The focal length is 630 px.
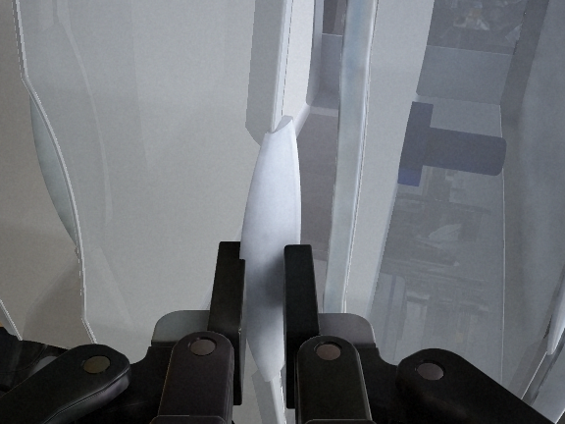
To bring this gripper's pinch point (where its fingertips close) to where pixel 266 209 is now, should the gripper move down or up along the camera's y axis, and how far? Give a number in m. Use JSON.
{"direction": "up", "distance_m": 0.018}

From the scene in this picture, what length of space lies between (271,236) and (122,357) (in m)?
0.050

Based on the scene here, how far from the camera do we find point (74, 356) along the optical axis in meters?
0.117

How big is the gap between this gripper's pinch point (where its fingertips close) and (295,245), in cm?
1.3

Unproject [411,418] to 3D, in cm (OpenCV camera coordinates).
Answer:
(2.4, 3.8, 11.6)

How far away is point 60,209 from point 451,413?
15.1 centimetres

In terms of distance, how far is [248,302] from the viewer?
16.2 centimetres

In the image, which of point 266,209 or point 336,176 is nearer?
point 266,209

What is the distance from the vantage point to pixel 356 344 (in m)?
0.131

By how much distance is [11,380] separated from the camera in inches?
66.02

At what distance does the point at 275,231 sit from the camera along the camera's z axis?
154mm

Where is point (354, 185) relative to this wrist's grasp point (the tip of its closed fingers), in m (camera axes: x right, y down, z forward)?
(0.026, -0.025, 0.025)

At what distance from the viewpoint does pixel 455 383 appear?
0.114m

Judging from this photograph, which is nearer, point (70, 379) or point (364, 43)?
point (70, 379)

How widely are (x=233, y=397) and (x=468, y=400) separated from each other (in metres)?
0.052

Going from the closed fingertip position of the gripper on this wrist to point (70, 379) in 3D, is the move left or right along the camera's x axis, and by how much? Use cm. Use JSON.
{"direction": "left", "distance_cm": 3.4}

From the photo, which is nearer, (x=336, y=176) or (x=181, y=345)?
(x=181, y=345)

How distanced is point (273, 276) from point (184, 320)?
3.3 centimetres

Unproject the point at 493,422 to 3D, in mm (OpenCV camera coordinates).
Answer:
(35, 35, 105)

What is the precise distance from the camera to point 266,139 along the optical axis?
136 millimetres

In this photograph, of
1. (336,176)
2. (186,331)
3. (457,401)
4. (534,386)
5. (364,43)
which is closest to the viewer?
(457,401)

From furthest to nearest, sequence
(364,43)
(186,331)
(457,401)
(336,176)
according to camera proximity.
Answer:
1. (336,176)
2. (364,43)
3. (186,331)
4. (457,401)

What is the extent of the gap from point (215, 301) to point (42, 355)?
1.847 m

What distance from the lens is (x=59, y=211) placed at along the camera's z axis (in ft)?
0.699

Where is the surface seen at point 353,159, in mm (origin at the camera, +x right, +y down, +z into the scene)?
(21, -15, 186)

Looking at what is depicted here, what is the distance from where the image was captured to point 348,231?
0.662 ft

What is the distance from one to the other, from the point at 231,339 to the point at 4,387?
556 millimetres
